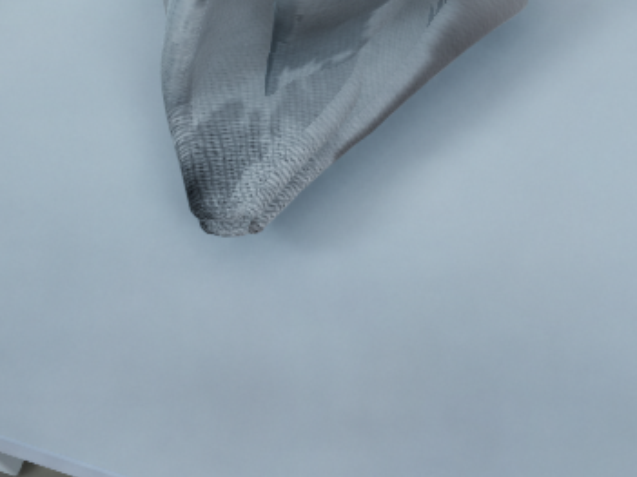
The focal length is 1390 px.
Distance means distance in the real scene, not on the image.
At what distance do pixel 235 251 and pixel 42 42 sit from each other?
10.7 cm

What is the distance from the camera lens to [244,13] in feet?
1.33

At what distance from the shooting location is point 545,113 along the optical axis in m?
0.41

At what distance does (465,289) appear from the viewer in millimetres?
388

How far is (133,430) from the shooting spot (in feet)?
1.27

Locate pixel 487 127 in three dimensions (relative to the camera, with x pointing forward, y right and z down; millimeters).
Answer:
(409, 49, -32)

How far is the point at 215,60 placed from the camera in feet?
1.31

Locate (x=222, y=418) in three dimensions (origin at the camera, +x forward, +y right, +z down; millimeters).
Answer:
(383, -27, 50)

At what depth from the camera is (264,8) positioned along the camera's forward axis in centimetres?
40.8

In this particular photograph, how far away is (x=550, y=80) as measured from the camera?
1.353ft

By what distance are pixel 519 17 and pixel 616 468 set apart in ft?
0.47

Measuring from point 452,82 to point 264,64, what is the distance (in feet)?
0.19

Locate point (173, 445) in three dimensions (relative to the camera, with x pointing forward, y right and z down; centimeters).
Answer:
(38.2, -4.0, 5.7)

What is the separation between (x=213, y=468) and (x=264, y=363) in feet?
0.11

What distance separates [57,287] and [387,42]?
121mm

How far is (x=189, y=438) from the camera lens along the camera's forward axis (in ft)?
1.25

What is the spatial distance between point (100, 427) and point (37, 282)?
53 mm

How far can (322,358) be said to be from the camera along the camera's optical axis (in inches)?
15.19
